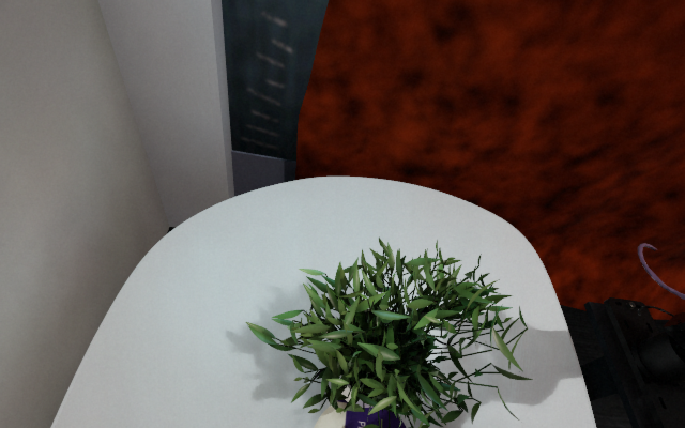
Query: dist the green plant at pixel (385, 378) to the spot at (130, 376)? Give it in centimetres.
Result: 32.4 centimeters.
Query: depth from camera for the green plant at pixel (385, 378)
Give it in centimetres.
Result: 28.6 centimeters.
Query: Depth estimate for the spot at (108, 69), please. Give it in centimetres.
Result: 53.3 centimeters.
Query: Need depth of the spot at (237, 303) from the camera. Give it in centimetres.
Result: 50.4 centimeters.
